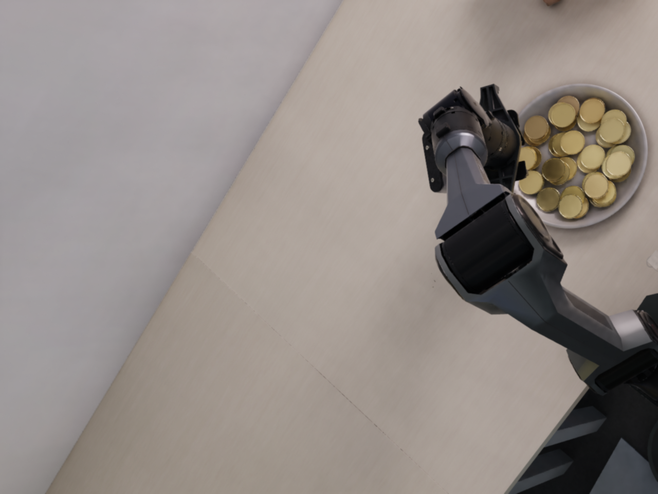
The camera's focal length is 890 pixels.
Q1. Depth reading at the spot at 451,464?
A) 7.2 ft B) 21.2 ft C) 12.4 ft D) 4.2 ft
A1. D

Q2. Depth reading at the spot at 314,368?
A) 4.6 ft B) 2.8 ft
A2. A

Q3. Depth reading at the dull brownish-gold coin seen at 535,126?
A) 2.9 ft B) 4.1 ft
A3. B

